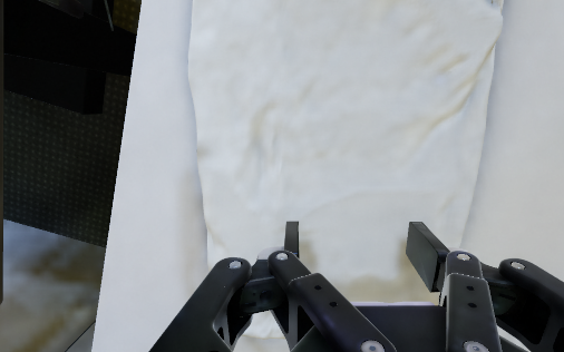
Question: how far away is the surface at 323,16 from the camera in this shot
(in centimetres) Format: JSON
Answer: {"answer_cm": 17.7}

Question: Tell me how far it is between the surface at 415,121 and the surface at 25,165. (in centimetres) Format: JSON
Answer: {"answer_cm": 153.9}

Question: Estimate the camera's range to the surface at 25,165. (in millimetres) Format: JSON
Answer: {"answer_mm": 1253}

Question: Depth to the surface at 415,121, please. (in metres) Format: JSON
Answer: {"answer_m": 0.180}

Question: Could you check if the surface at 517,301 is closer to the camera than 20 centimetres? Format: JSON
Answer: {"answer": true}

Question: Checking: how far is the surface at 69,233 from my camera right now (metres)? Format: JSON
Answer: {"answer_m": 1.312}

